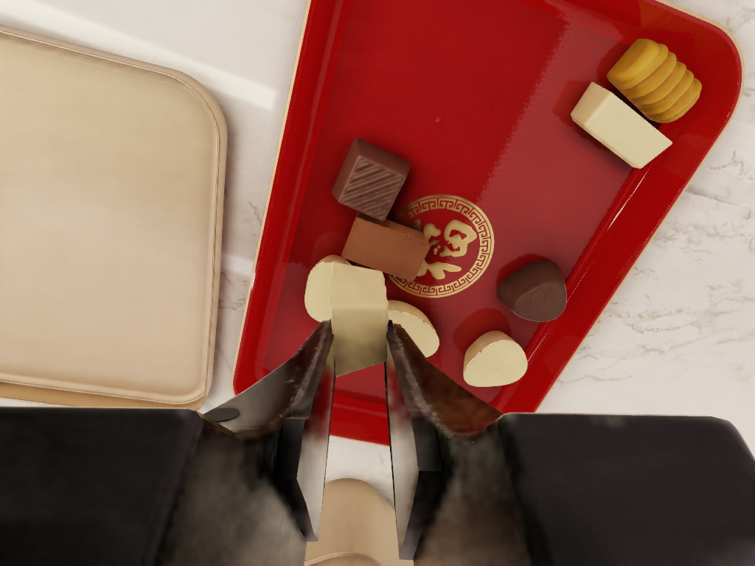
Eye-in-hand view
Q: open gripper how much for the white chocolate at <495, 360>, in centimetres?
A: From the image, the width of the white chocolate at <495, 360> is estimated at 3.2 cm.
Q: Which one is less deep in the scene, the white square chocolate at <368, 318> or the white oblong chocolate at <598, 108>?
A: Depth-wise, of the white square chocolate at <368, 318> and the white oblong chocolate at <598, 108>, the nearer is the white square chocolate.
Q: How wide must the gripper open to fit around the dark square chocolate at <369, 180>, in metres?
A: The dark square chocolate at <369, 180> measures 0.028 m across.
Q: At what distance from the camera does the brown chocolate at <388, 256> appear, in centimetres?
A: The depth of the brown chocolate at <388, 256> is 20.6 cm.
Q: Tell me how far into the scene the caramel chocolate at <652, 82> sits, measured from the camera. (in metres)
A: The camera sees the caramel chocolate at <652, 82> at a depth of 0.171 m.
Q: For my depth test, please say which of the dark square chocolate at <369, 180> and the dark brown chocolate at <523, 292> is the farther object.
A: Measured from the camera, the farther of the dark square chocolate at <369, 180> and the dark brown chocolate at <523, 292> is the dark brown chocolate.
